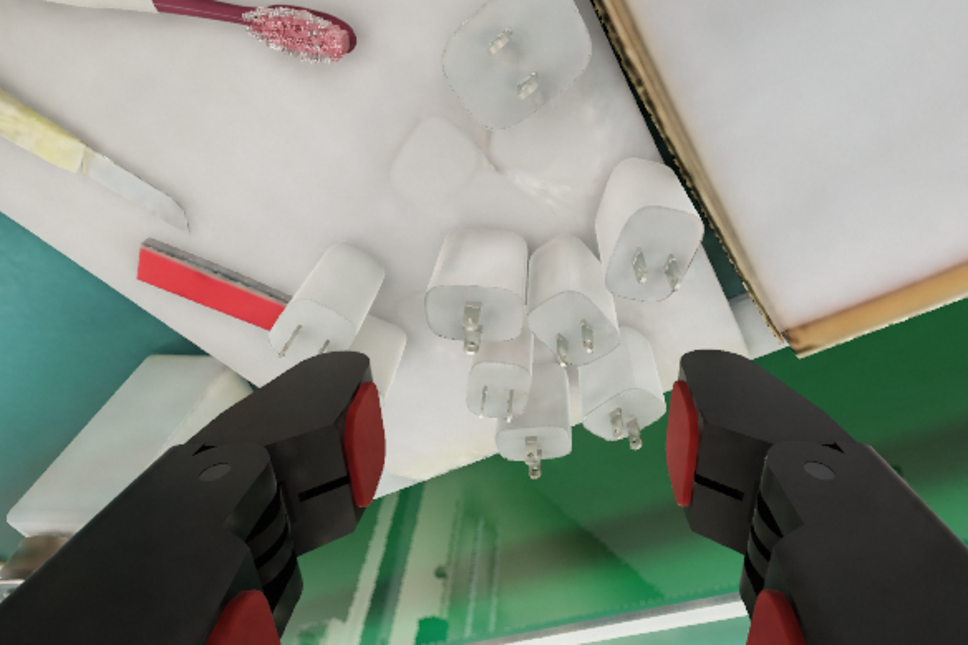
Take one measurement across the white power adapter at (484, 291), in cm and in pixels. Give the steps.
True span ≈ 3.9 cm
Edge pixels: (427, 288), (525, 294)
Span in pixels = sqrt((525 - 427)^2 + (294 - 288)^2) = 98 px
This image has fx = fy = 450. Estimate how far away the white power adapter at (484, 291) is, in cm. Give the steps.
Depth = focal length * true span / span in pixels = 450 * 3.9 / 98 = 17.9 cm
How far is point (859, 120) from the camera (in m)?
0.177
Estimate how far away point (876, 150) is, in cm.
18.4
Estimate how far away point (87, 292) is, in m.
0.257
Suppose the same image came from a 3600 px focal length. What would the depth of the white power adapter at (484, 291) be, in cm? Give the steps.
Depth = focal length * true span / span in pixels = 3600 * 3.9 / 98 = 143.3 cm
